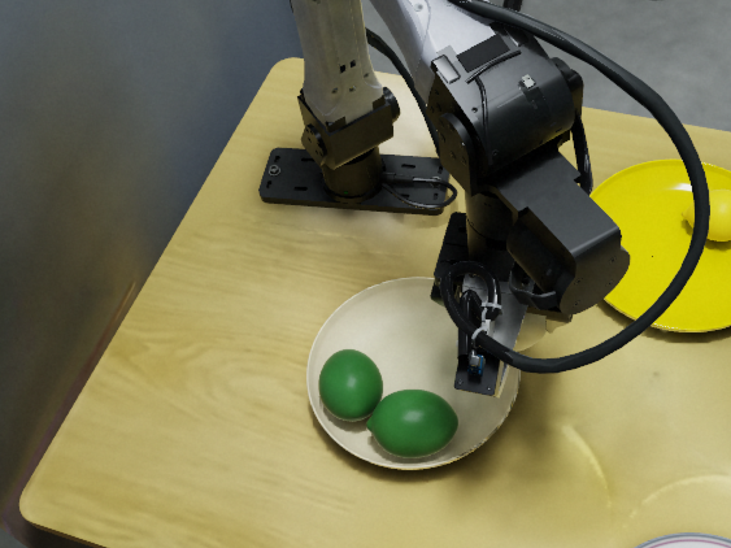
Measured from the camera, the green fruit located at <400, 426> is 82.1 centimeters away.
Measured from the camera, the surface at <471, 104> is 58.2 centimeters away.
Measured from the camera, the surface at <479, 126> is 57.9 centimeters away.
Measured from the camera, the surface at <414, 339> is 93.1 centimeters away.
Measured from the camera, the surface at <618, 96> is 204.9 centimeters away.
